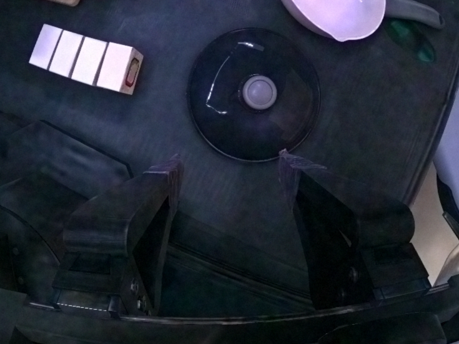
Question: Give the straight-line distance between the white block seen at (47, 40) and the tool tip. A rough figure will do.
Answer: 0.18 m in a straight line.

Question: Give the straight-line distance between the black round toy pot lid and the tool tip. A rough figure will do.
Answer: 0.11 m in a straight line.

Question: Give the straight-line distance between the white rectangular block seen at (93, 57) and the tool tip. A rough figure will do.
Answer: 0.14 m in a straight line.

